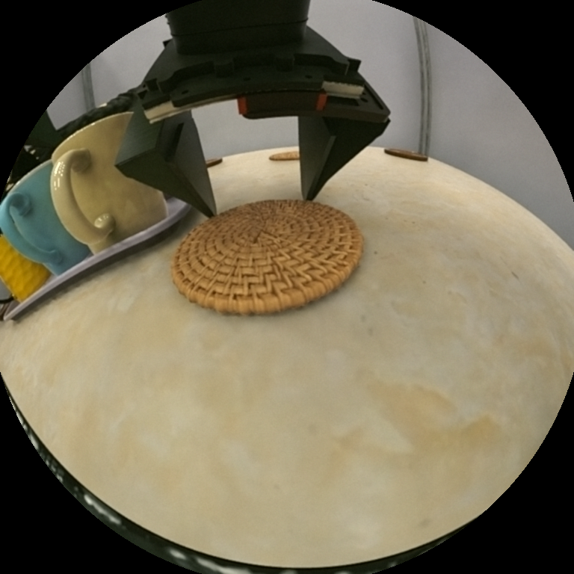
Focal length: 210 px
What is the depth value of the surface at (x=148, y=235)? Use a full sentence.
From the lens, the surface at (x=148, y=235) is about 105 mm away.
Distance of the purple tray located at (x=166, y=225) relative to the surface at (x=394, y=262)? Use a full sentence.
distance from the surface at (x=394, y=262) to the purple tray located at (x=166, y=225) is roughly 131 mm
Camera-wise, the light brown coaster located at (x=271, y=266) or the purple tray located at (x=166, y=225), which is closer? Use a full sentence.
In this photo, of the light brown coaster located at (x=271, y=266) and the purple tray located at (x=166, y=225), the one closer to the camera is the light brown coaster.
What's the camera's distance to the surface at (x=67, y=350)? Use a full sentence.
From the viewpoint of this photo, the surface at (x=67, y=350) is 60 mm away.
